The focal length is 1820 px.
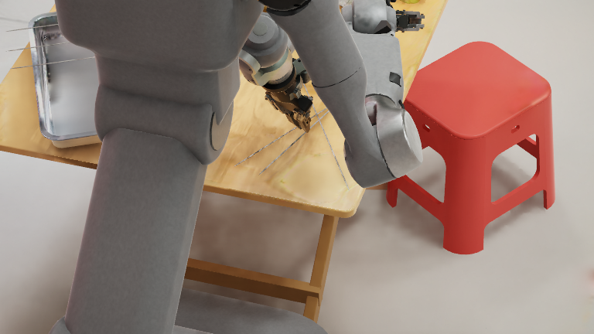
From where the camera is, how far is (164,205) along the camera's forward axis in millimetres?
2925

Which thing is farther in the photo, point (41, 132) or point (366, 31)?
point (41, 132)

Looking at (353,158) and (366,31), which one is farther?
(366,31)

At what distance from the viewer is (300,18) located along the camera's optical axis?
2.76 metres

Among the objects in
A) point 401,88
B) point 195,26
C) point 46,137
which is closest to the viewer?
point 195,26

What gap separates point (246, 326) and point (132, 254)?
56.3cm

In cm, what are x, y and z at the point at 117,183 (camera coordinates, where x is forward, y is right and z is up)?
(294.5, -28.9, -2.7)

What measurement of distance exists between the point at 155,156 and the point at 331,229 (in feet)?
2.87

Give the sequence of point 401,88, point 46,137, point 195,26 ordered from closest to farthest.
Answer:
1. point 195,26
2. point 401,88
3. point 46,137

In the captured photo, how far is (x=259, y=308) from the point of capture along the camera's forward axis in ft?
11.43

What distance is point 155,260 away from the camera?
292.1 centimetres

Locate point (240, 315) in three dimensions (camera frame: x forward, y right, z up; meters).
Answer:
(3.465, -0.106, -0.283)

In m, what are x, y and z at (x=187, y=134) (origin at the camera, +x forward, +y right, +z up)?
(2.918, -0.175, 0.053)

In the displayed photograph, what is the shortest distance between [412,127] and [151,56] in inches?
17.08

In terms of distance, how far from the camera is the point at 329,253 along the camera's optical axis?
3.76 meters

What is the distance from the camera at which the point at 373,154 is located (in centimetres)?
287.0

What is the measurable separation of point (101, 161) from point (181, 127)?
0.15 meters

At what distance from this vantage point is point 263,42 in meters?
3.13

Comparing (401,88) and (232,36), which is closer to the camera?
(232,36)

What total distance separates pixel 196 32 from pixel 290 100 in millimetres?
556

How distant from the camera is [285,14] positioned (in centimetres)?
276.9

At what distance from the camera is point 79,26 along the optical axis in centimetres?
284.3

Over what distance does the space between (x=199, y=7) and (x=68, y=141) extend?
2.490 ft
